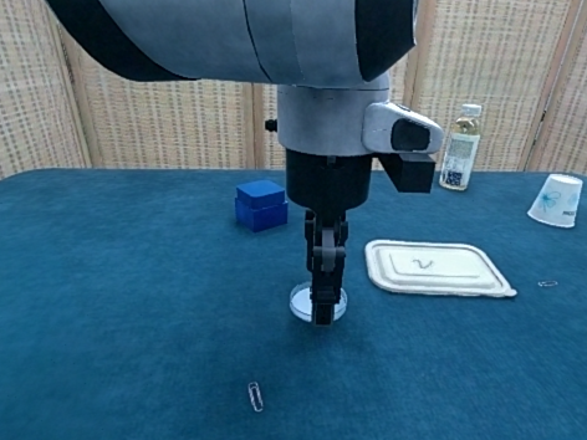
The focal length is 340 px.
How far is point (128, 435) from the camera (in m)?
0.247
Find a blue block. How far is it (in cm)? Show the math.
Pixel: (263, 213)
Opposite edges: (235, 206), (286, 206)
Apparent size = 286 − 235 = 51 px
Real size ≈ 8.5 cm
Depth = focal length × real size ÷ apparent size = 340 × 8.5 ÷ 51 = 56.7 cm
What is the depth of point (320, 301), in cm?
28.5
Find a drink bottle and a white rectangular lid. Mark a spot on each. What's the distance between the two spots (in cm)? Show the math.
Drink bottle: at (453, 175), depth ≈ 76.0 cm
White rectangular lid: at (427, 261), depth ≈ 47.5 cm
Difference across the image ≈ 21.3 cm
Depth difference = 76.0 − 47.5 = 28.5 cm
Distance = √(difference across the image² + depth difference²) = √(21.3² + 28.5²) = 35.6 cm
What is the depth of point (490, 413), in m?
0.282
